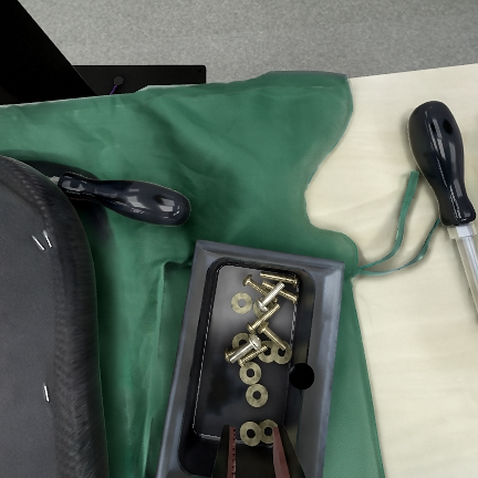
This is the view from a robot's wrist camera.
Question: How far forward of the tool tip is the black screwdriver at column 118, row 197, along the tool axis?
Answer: approximately 1.1 inches

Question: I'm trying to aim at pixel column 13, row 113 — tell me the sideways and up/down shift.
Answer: 8.7 inches to the left, 9.8 inches up

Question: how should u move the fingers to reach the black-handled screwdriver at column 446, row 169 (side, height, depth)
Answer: 6.3 inches to the right, 7.2 inches up, 1.4 inches forward

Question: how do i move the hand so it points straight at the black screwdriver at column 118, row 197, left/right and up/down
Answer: 4.0 inches to the left, 6.3 inches up

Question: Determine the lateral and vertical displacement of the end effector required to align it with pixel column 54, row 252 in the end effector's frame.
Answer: 5.3 inches to the left, 4.5 inches up

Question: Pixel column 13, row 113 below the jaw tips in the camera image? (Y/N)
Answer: N

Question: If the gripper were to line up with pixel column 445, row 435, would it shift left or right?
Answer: right

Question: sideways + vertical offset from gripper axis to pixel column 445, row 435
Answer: 6.2 inches to the right, 1.2 inches down

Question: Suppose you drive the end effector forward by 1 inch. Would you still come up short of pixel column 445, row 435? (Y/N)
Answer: Y

